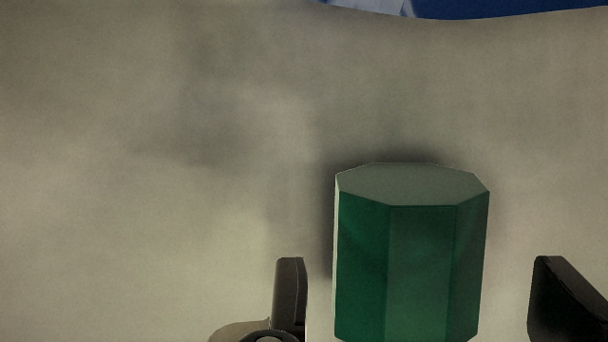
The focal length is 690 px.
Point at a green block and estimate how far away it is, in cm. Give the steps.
Pixel: (417, 257)
Endpoints: (333, 250), (484, 255)
Size in pixels = √((484 − 333)² + (255 − 250)²) = 151 px
Real size ≈ 3.7 cm
Distance = focal length × real size / size in pixels = 690 × 3.7 / 151 = 16.9 cm
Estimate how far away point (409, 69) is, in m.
0.186
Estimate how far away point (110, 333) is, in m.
0.205
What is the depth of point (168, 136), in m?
0.189
